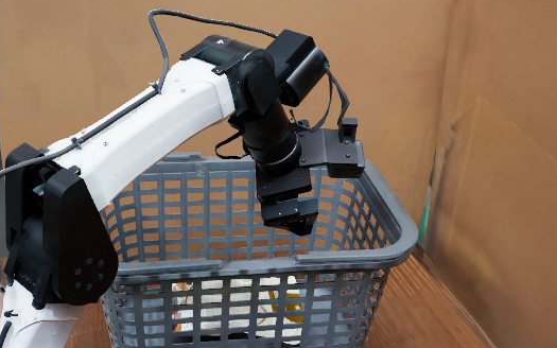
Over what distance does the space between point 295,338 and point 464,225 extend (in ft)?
1.376

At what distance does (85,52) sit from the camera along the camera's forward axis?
1004mm

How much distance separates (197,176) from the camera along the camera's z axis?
3.335 feet

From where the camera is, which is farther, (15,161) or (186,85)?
(186,85)

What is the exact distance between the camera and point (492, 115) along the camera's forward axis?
102.1cm

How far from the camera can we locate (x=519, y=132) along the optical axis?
3.164 ft

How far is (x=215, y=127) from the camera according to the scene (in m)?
1.115

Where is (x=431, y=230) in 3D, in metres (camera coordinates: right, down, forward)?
(0.290, 0.108, 1.245)

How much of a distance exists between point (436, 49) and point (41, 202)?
782 millimetres

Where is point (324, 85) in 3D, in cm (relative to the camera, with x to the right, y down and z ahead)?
(7.8, -15.2, 112.3)

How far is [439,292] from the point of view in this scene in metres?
1.201

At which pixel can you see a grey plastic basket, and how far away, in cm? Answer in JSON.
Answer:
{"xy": [324, 346], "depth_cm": 88.9}

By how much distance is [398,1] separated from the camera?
3.548 feet

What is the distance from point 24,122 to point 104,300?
380mm

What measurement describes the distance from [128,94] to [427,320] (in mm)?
631

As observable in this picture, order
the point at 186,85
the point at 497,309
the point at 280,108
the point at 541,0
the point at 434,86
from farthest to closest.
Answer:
the point at 434,86 → the point at 497,309 → the point at 541,0 → the point at 280,108 → the point at 186,85

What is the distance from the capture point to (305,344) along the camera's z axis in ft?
2.883

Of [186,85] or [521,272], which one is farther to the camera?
[521,272]
